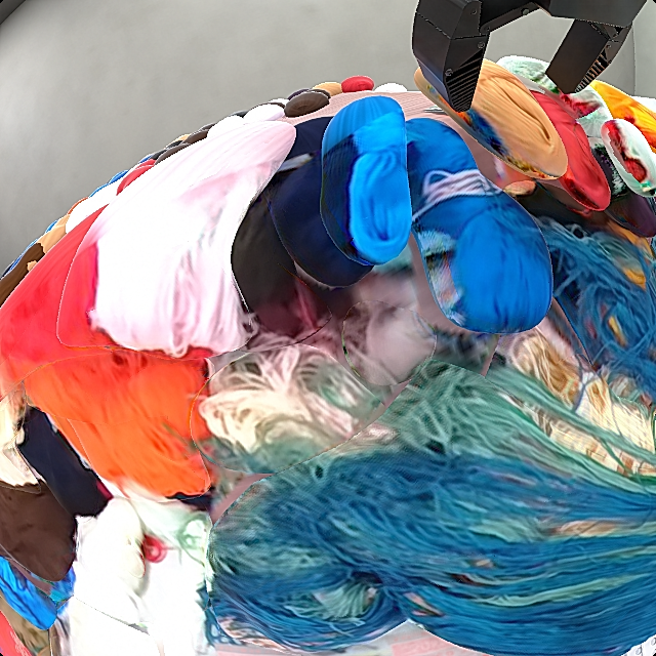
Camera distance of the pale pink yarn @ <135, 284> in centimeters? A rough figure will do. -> ~17 cm
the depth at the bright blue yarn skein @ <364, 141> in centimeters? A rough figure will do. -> ~17 cm
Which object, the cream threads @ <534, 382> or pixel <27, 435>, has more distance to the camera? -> Pixel <27, 435>
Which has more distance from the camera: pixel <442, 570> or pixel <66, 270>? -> Pixel <66, 270>
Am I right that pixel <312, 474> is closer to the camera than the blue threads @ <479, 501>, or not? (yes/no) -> No
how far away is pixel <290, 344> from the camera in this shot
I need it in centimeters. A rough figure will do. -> ~24 cm
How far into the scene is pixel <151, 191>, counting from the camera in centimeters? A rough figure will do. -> ~17 cm
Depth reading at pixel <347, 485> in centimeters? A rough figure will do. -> ~18 cm
